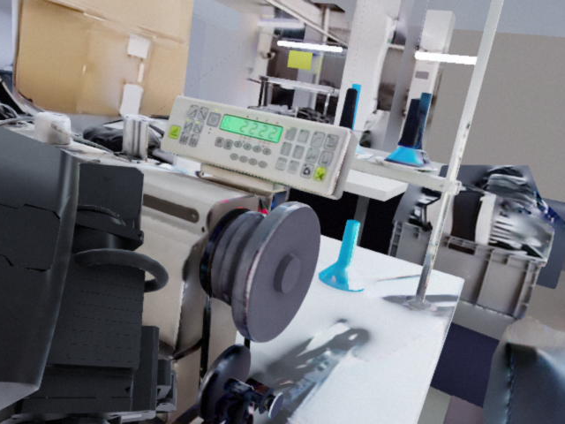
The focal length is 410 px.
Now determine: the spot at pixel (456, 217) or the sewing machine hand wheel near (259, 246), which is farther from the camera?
the spot at pixel (456, 217)
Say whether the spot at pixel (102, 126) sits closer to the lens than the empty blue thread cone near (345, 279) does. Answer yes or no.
no
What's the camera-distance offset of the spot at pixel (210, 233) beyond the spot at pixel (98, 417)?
22.6 centimetres
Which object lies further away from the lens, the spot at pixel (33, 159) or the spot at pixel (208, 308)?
the spot at pixel (208, 308)
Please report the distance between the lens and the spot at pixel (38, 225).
12.2 centimetres
